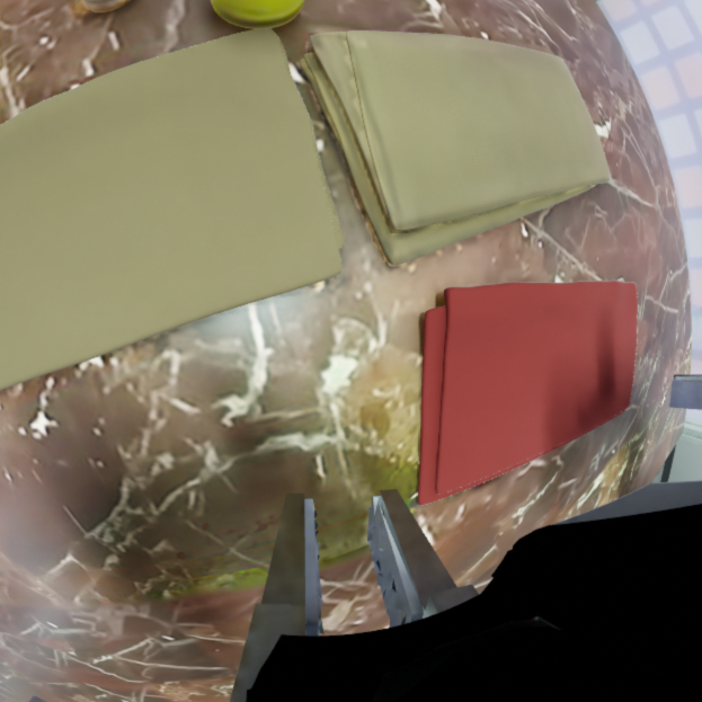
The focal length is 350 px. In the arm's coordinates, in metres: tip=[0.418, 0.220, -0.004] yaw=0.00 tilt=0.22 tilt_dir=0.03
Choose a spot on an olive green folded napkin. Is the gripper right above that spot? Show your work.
Olive green folded napkin: pixel (201, 187)
Where the gripper would land: (282, 409)
Error right in the image ~ -0.037 m
Error up in the image ~ 0.103 m
Image right, in the arm's axes = (cos(yaw), sin(yaw)) = (cos(0.00), sin(0.00)) = (1.000, 0.000)
Image up, in the arm's axes = (-sin(yaw), cos(yaw)) = (0.000, 1.000)
Move = error right * image right + error up * image up = -0.037 * (1.000, 0.000) + 0.103 * (0.000, 1.000) = (-0.037, 0.103) m
New position = tip + move = (0.418, 0.220) + (-0.037, 0.103) = (0.381, 0.323) m
Length of the move = sqrt((-0.037)**2 + 0.103**2) = 0.109 m
Lined up (within 0.02 m)? 0.109 >= 0.02, so no
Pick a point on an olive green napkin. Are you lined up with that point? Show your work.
Olive green napkin: pixel (420, 243)
Where the gripper would land: (282, 409)
Error right in the image ~ 0.069 m
Error up in the image ~ 0.081 m
Image right, in the arm's axes = (cos(yaw), sin(yaw)) = (cos(0.00), sin(0.00)) = (1.000, 0.000)
Image up, in the arm's axes = (-sin(yaw), cos(yaw)) = (0.000, 1.000)
Move = error right * image right + error up * image up = 0.069 * (1.000, 0.000) + 0.081 * (0.000, 1.000) = (0.069, 0.081) m
New position = tip + move = (0.418, 0.220) + (0.069, 0.081) = (0.487, 0.301) m
Length of the move = sqrt(0.069**2 + 0.081**2) = 0.106 m
Lined up (within 0.02 m)? 0.106 >= 0.02, so no
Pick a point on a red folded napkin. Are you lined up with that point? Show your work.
Red folded napkin: pixel (524, 367)
Where the gripper would land: (282, 409)
Error right in the image ~ 0.150 m
Error up in the image ~ 0.010 m
Image right, in the arm's axes = (cos(yaw), sin(yaw)) = (cos(0.00), sin(0.00)) = (1.000, 0.000)
Image up, in the arm's axes = (-sin(yaw), cos(yaw)) = (0.000, 1.000)
Move = error right * image right + error up * image up = 0.150 * (1.000, 0.000) + 0.010 * (0.000, 1.000) = (0.150, 0.010) m
New position = tip + move = (0.418, 0.220) + (0.150, 0.010) = (0.568, 0.230) m
Length of the move = sqrt(0.150**2 + 0.010**2) = 0.150 m
Lined up (within 0.02 m)? 0.150 >= 0.02, so no
